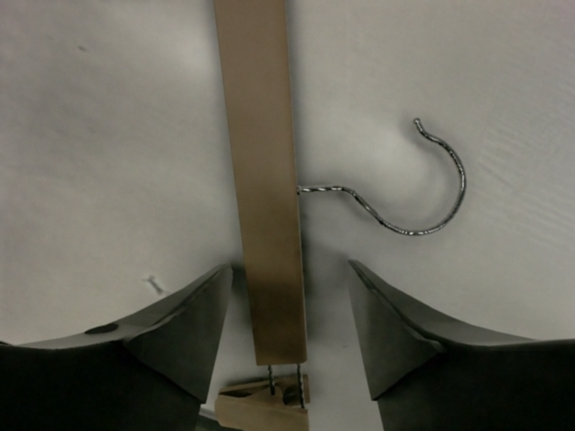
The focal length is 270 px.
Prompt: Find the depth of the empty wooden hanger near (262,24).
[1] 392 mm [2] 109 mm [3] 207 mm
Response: [2] 109 mm

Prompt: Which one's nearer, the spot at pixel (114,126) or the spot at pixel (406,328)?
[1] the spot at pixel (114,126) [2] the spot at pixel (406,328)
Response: [2] the spot at pixel (406,328)

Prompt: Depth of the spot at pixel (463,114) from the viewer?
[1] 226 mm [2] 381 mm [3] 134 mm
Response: [3] 134 mm

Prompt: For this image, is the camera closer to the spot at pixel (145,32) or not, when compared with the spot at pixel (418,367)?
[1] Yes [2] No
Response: [2] No

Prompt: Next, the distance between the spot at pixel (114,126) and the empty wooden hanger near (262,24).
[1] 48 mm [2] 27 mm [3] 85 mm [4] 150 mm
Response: [3] 85 mm

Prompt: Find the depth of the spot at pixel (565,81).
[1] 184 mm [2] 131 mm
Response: [2] 131 mm

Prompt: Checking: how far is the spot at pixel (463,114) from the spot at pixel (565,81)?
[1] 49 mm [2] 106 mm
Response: [1] 49 mm

